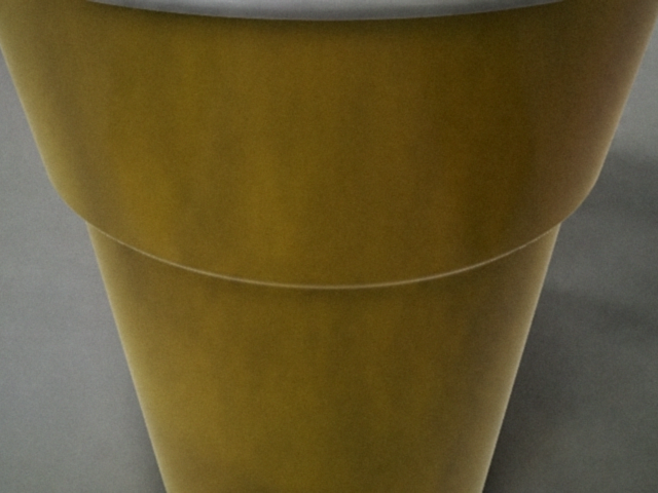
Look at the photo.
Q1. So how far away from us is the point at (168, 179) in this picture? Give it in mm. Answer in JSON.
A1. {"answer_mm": 67}

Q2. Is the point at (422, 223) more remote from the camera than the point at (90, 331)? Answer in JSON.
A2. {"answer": false}

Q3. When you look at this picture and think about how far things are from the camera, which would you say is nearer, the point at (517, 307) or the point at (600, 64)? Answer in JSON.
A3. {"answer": "point at (600, 64)"}

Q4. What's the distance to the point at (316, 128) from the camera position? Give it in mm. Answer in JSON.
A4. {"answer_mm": 60}

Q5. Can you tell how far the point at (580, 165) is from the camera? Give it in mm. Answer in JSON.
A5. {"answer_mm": 75}

